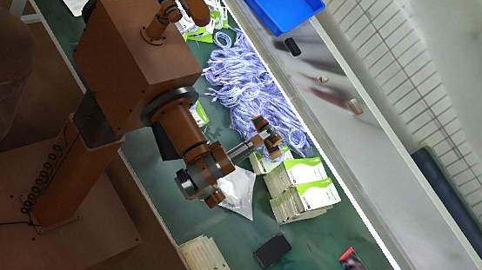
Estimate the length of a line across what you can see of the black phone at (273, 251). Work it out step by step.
Actual span ≈ 7.9 cm
Endpoints: (266, 242), (279, 259)
Apparent span = √((279 − 266)² + (259 − 242)²) = 21 px
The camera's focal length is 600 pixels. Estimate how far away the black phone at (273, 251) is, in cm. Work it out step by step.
Depth = focal length × actual span / apparent span = 600 × 7.9 / 21 = 225.7 cm
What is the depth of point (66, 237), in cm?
233.7
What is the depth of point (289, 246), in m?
2.26
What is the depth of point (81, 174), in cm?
199.0
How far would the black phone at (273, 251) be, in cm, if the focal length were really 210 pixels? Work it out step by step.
Depth = focal length × actual span / apparent span = 210 × 7.9 / 21 = 79.0 cm
